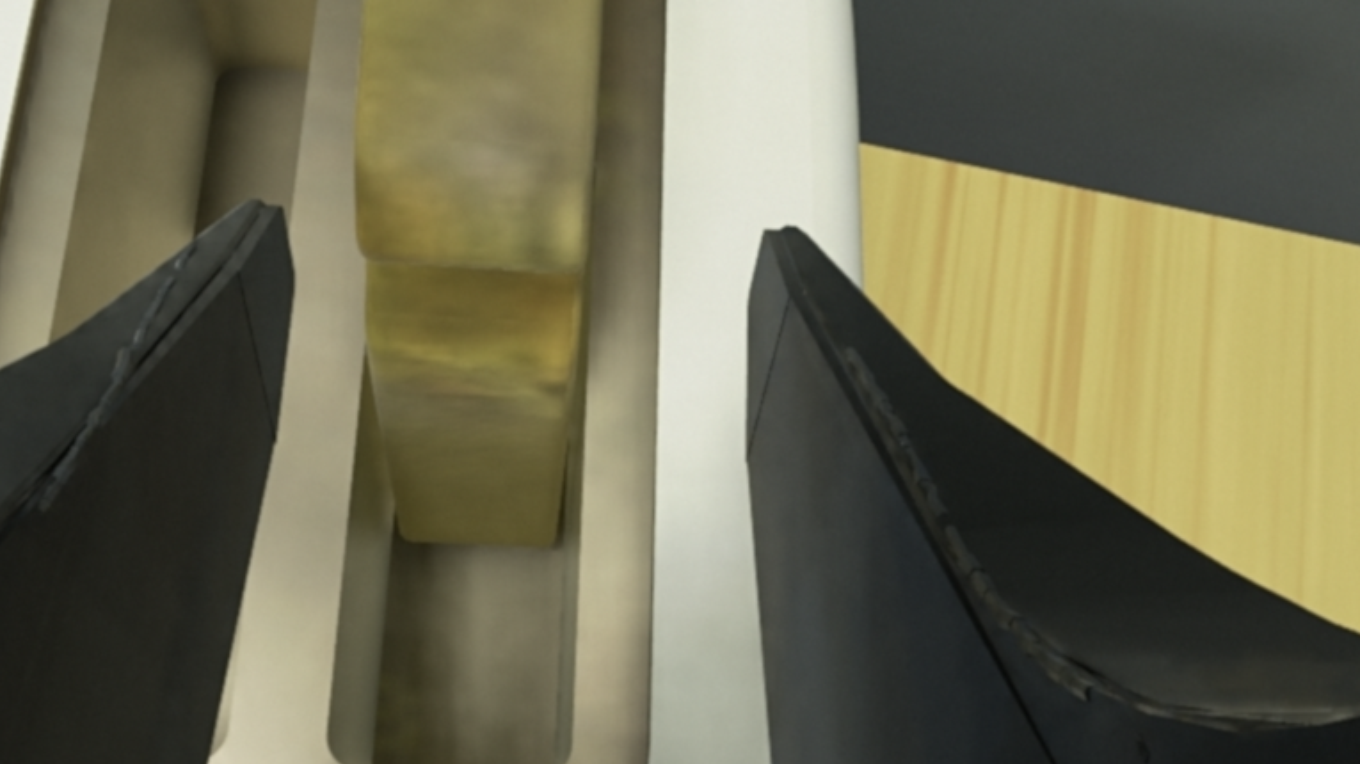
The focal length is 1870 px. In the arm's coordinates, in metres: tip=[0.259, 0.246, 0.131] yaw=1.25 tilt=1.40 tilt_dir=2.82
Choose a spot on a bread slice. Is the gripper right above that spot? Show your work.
Bread slice: pixel (457, 127)
Where the gripper would land: (502, 661)
Gap right in the image: about -0.008 m
Gap up in the image: about 0.027 m
Image right, in the arm's axes = (cos(yaw), sin(yaw)) = (cos(1.25), sin(1.25)) = (0.315, 0.949)
Image up, in the arm's axes = (-sin(yaw), cos(yaw)) = (-0.949, 0.315)
Move = gap right * image right + gap up * image up = -0.008 * (0.315, 0.949) + 0.027 * (-0.949, 0.315) = (-0.028, 0.001) m
Target = tip + move = (0.259, 0.246) + (-0.028, 0.001) = (0.231, 0.247) m
Distance to move = sqrt((-0.028)^2 + 0.001^2) = 0.028 m
Lined up (within 0.02 m)? 0.028 >= 0.02, so no
